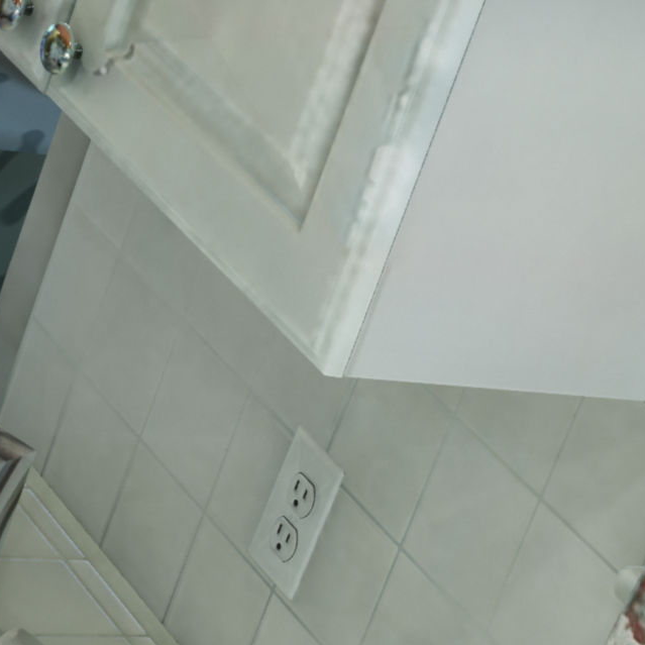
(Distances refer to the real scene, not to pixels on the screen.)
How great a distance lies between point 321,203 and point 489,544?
0.433 metres

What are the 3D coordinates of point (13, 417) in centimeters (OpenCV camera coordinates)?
(-26.7, 8.2, 259.3)

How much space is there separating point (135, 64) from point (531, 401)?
0.369 metres

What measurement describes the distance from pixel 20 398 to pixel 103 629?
0.958ft

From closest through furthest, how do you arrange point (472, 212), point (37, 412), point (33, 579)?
point (472, 212) < point (33, 579) < point (37, 412)

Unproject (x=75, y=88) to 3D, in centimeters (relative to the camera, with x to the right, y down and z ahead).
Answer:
(-16.1, -15.2, 194.5)

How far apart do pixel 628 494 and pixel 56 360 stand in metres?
0.729

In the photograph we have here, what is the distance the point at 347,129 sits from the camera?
170.0 cm

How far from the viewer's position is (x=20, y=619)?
2.340m

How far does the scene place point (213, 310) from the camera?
92.82 inches

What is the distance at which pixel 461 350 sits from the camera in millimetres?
1758

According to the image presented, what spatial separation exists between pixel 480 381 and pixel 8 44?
44.9 cm

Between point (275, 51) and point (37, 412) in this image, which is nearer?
point (275, 51)

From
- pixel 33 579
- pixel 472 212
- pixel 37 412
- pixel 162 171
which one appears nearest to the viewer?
pixel 472 212

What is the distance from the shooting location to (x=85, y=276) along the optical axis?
2514 millimetres

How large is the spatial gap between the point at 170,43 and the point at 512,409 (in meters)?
0.381

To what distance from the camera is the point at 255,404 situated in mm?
2303

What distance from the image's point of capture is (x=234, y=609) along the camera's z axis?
2.308 m

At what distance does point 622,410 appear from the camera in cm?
196.8

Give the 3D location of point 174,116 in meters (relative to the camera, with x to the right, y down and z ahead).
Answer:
(-0.092, -0.127, 1.848)

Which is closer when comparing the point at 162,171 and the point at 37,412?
the point at 162,171

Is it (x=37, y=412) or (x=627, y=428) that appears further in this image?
(x=37, y=412)

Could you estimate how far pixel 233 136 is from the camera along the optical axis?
1805 mm
